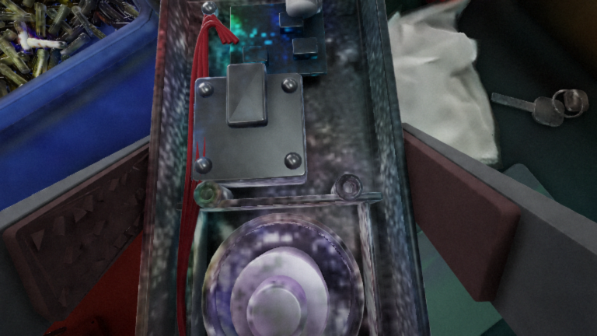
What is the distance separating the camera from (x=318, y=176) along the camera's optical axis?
92 mm

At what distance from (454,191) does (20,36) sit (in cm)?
72.6

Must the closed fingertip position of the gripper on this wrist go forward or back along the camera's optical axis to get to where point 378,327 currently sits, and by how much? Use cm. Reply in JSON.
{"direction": "back", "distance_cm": 2.3}

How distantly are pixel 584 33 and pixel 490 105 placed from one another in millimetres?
91

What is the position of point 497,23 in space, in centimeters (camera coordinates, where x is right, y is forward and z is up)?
(18.3, 25.0, 13.2)

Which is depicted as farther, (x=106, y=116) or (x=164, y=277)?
(x=106, y=116)

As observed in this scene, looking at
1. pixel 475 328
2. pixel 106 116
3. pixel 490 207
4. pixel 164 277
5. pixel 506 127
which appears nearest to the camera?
pixel 490 207

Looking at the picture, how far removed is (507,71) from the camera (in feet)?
0.788

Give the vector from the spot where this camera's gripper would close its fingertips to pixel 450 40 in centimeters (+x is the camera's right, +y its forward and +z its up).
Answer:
(12.7, 12.3, 9.8)

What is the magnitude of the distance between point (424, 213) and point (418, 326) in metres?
0.027

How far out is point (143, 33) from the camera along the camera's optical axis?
0.288 meters

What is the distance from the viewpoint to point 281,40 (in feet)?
0.300

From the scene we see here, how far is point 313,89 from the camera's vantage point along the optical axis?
0.099 meters

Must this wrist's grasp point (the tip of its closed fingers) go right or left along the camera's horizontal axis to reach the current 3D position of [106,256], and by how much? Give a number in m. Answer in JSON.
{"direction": "left", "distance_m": 0.036}

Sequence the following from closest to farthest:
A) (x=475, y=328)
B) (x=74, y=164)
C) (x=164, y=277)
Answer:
(x=164, y=277) < (x=475, y=328) < (x=74, y=164)

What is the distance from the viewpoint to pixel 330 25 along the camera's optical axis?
0.344 feet

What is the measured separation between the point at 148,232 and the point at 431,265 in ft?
0.645

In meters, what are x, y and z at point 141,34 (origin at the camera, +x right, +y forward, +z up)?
(-0.166, 0.288, 0.141)

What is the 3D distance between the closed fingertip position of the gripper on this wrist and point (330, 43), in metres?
0.048

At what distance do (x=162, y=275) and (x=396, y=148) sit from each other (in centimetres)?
7.4

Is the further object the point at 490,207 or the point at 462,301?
the point at 462,301

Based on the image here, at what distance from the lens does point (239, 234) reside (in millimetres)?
76

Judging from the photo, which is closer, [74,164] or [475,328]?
[475,328]

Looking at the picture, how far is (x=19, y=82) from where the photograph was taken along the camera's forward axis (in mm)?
477

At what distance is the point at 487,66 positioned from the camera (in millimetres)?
242

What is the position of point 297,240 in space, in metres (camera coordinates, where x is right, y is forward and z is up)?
(0.000, 0.080, -0.021)
